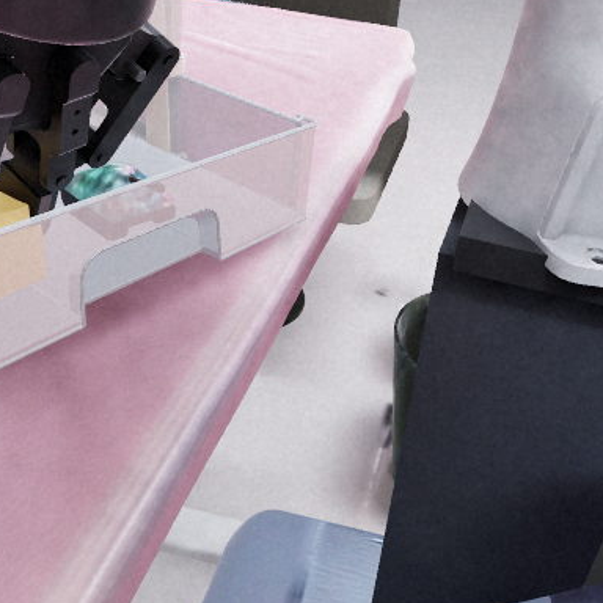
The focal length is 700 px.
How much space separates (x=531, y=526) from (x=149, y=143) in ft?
1.137

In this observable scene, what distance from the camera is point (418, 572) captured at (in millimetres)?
520

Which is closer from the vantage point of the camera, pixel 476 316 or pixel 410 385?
pixel 476 316

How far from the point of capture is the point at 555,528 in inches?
17.81

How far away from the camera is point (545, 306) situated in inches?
14.58

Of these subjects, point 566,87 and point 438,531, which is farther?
point 438,531

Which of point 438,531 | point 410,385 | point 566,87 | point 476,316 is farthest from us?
point 410,385

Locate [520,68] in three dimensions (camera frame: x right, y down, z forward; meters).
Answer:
(0.113, -0.120, 0.348)

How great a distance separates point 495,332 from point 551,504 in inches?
5.32

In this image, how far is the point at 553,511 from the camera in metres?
0.445

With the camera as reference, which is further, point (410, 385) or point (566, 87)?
point (410, 385)

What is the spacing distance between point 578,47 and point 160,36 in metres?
0.188

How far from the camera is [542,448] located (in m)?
0.421

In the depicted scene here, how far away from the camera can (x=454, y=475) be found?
45.7 centimetres

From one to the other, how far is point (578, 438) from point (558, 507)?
6.1cm

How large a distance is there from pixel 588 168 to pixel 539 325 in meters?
0.095

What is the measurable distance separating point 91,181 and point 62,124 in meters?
0.093

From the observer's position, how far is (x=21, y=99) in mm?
224

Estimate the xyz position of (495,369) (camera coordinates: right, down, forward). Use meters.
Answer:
(0.113, 0.040, 0.403)

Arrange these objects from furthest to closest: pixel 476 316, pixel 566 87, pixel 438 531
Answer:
pixel 438 531 → pixel 476 316 → pixel 566 87

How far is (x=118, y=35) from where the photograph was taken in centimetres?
20.5

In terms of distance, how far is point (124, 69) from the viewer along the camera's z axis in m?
0.272

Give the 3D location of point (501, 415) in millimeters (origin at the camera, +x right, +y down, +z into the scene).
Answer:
(121, 69, 419)
